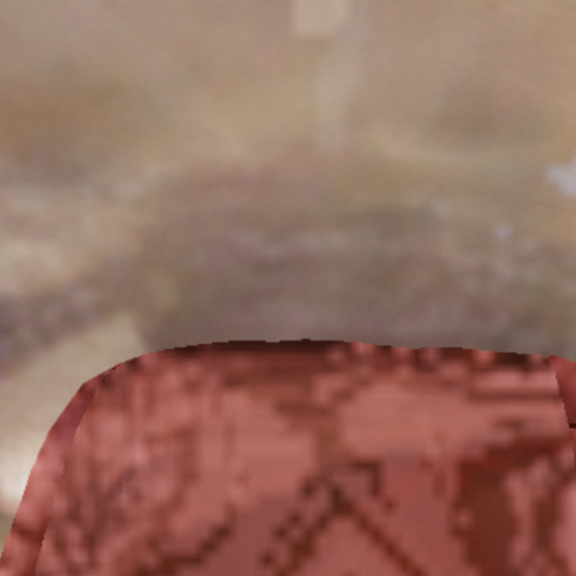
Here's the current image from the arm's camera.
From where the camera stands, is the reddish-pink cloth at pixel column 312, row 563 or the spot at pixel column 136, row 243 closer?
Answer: the reddish-pink cloth at pixel column 312, row 563
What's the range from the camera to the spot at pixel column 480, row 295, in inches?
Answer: 6.7 in
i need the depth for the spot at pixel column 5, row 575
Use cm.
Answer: 7.6 cm
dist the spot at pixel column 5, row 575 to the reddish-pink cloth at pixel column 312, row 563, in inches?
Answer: 2.2 in
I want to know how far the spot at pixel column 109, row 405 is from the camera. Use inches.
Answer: 2.8 in
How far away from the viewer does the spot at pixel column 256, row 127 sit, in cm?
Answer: 11.7 cm
